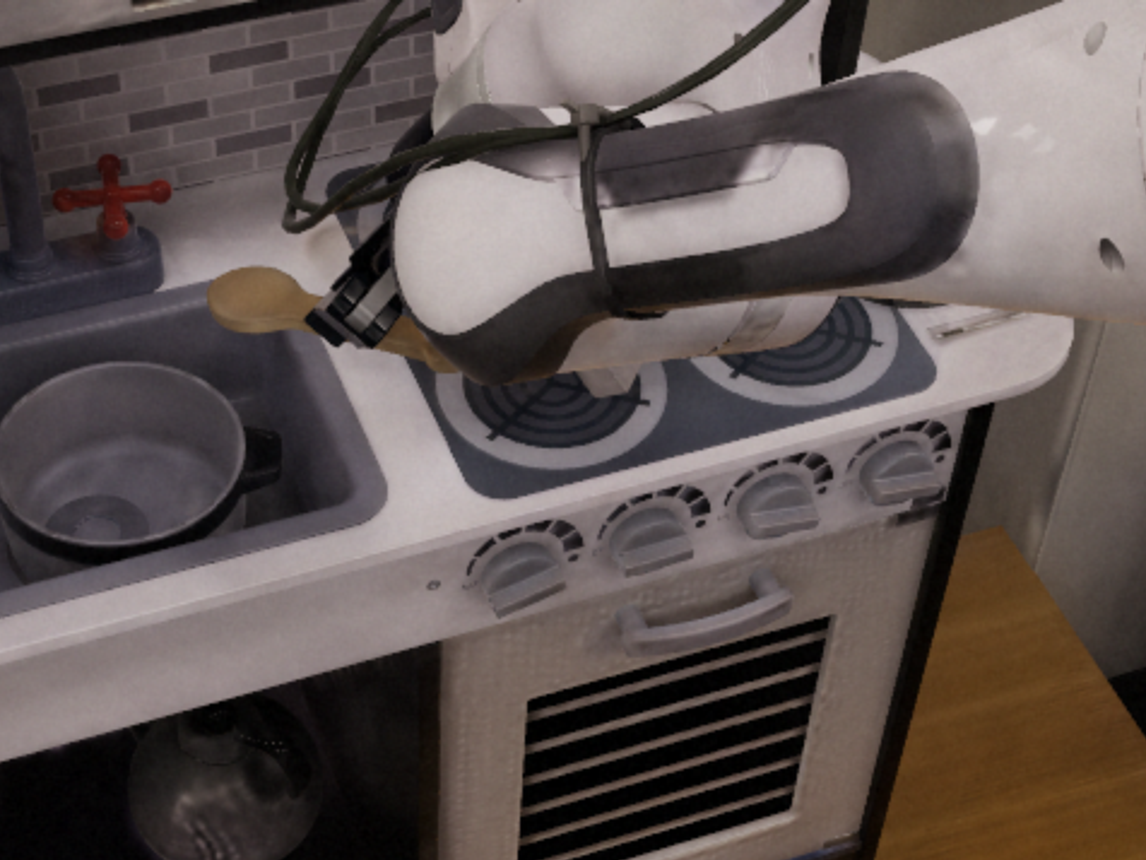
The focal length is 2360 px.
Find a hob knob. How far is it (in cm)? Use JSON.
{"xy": [636, 533], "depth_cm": 119.0}
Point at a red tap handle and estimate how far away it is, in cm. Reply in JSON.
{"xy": [114, 227], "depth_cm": 117.3}
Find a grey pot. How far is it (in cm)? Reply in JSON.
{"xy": [152, 432], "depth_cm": 123.7}
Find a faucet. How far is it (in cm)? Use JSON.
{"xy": [27, 196], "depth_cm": 116.4}
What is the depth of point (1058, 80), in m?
0.68
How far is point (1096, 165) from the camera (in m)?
0.67
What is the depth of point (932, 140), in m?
0.68
